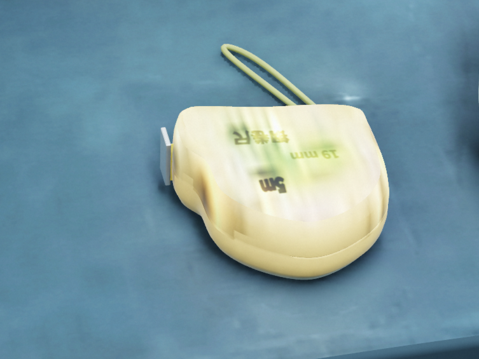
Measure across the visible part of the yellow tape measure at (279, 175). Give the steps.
True span ≈ 8.8 cm
Endpoints: (176, 122), (382, 228)
Span in the image = √((382 - 176)² + (228 - 122)²) = 232 px
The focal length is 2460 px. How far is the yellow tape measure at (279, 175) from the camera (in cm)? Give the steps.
Distance = focal length × true span / span in the image = 2460 × 8.8 / 232 = 93.3 cm
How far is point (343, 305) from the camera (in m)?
0.90
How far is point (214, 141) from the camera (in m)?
0.91
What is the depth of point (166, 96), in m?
0.98
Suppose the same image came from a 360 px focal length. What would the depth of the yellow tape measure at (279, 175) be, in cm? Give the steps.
Distance = focal length × true span / span in the image = 360 × 8.8 / 232 = 13.7 cm
